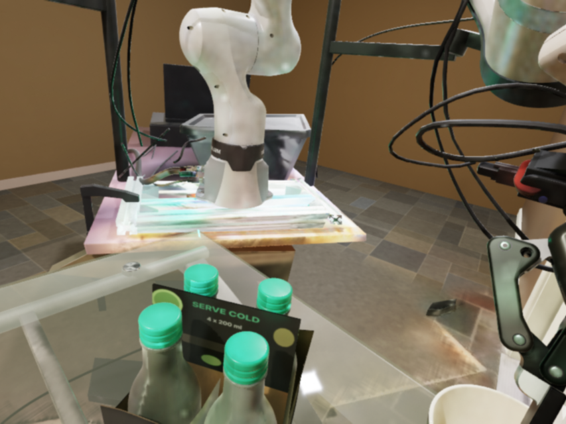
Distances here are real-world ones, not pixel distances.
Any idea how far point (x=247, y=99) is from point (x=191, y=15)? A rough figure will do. The straight-line distance between point (x=247, y=99) and point (x=191, y=15) is 17 centimetres.
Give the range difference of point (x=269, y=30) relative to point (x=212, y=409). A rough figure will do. The difference in camera distance, point (x=269, y=30) minus point (x=212, y=409), is 42 centimetres.
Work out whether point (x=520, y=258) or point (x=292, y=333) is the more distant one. Of point (x=520, y=258) and point (x=292, y=333), the one with the larger depth is point (x=292, y=333).
